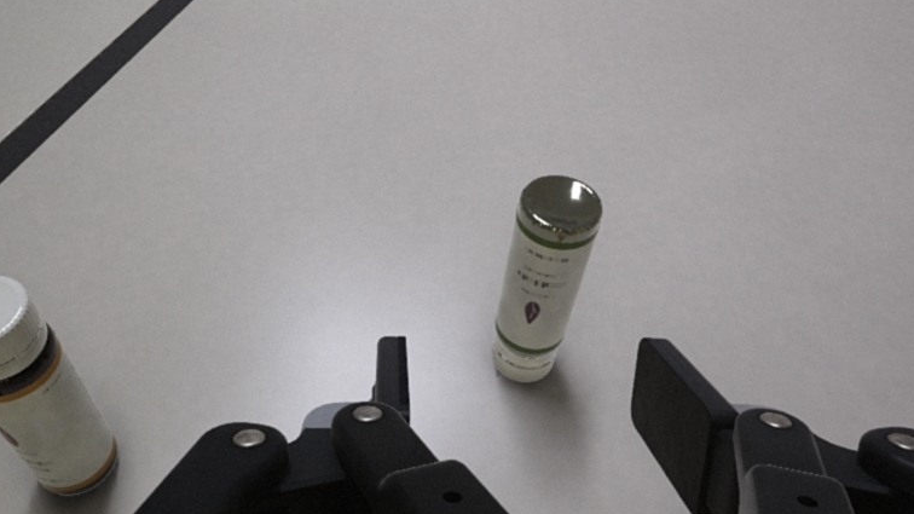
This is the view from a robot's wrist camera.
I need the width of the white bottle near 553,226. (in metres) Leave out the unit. 0.023
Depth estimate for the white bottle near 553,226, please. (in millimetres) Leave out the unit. 194
